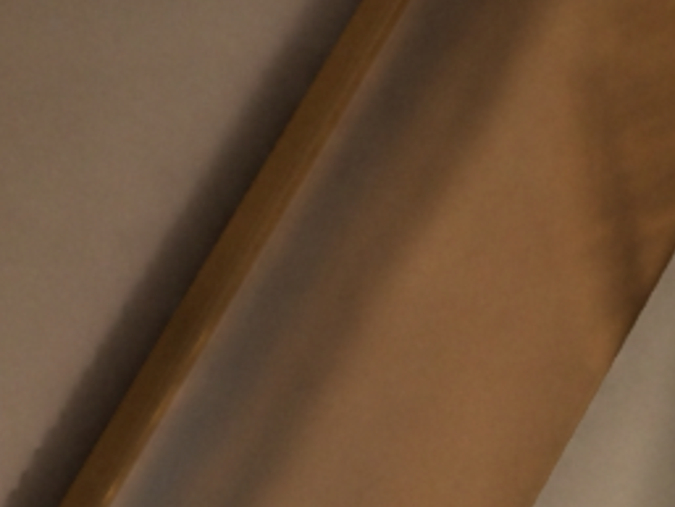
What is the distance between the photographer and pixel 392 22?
0.336ft

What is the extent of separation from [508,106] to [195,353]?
29 millimetres

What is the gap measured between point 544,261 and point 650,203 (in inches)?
0.43

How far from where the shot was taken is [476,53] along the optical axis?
0.106 metres

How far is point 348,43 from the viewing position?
104mm

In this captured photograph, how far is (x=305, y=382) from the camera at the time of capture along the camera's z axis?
0.345ft

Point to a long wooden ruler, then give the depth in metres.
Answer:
(458,151), 0.108 metres

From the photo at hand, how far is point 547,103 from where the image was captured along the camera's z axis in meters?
0.111

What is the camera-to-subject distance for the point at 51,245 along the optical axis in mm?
100

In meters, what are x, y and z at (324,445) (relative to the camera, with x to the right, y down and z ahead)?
(-0.001, 0.014, 0.107)

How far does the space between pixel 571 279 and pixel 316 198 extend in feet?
0.081

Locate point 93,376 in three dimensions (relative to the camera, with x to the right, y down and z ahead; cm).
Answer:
(-1.7, 0.8, 10.4)

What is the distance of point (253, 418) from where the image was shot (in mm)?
104

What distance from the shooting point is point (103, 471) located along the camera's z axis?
0.329ft
